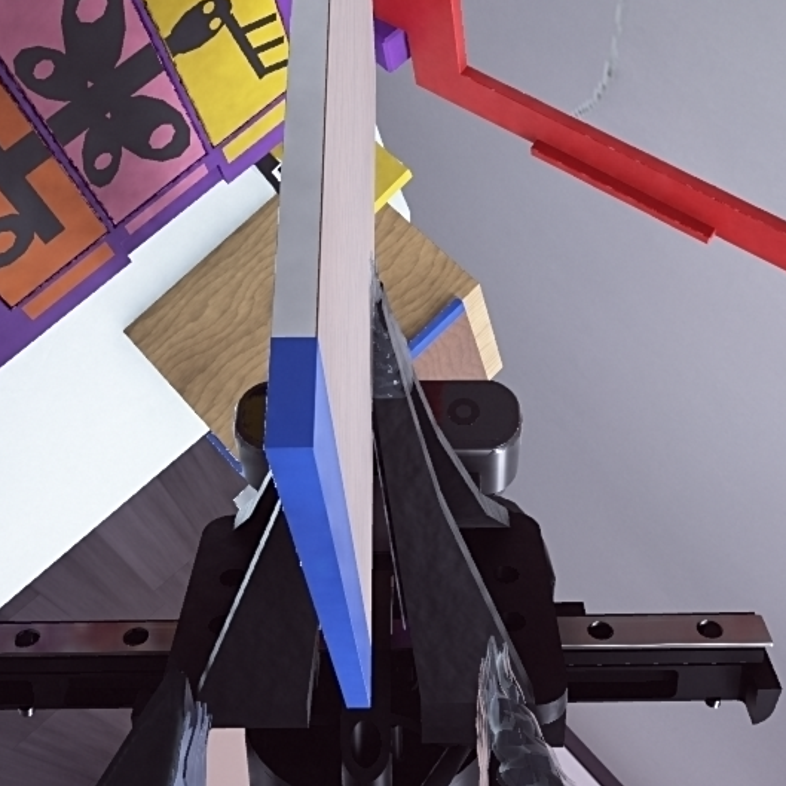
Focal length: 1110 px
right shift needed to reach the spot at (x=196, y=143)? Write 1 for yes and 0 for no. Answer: 0
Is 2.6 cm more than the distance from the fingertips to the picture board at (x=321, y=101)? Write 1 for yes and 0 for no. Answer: 0
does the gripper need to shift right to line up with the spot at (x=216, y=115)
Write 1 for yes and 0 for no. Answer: 0
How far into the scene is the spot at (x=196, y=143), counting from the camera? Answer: Around 32.4 cm.
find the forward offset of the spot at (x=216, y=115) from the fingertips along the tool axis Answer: About 21.7 cm.
